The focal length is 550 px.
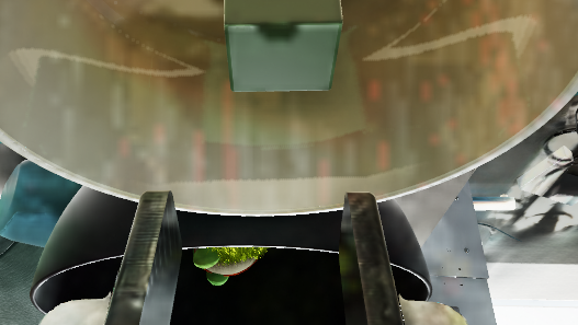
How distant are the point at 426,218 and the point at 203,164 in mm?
278

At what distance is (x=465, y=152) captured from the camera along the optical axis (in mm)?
141

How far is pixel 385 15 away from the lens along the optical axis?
0.170 meters

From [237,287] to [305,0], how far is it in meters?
0.225

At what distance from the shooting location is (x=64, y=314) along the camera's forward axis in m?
0.097

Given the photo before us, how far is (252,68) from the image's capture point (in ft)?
0.484

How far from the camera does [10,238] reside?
308 millimetres

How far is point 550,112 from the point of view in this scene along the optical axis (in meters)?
0.118

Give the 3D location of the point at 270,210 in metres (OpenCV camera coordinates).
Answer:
(-0.005, 0.014, 0.161)

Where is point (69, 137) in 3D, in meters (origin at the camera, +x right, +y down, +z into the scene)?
(-0.055, -0.006, 0.137)

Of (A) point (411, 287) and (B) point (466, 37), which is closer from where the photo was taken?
(B) point (466, 37)

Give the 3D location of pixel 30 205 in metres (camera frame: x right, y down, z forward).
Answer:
(-0.134, 0.022, 0.282)

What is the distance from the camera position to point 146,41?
168 millimetres

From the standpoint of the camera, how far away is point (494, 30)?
0.452ft

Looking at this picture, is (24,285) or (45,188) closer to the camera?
(45,188)

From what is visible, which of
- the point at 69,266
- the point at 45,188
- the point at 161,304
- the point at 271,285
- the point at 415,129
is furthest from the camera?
the point at 271,285

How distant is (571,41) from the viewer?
0.353 ft

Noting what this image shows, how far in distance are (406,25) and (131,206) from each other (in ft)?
0.349

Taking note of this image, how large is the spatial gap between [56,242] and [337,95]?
11.4cm

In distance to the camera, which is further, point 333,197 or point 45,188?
point 45,188

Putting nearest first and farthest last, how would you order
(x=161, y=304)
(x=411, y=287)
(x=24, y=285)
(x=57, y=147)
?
(x=161, y=304) < (x=57, y=147) < (x=411, y=287) < (x=24, y=285)

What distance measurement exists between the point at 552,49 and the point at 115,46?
0.377 ft

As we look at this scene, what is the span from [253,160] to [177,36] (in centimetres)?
4.7
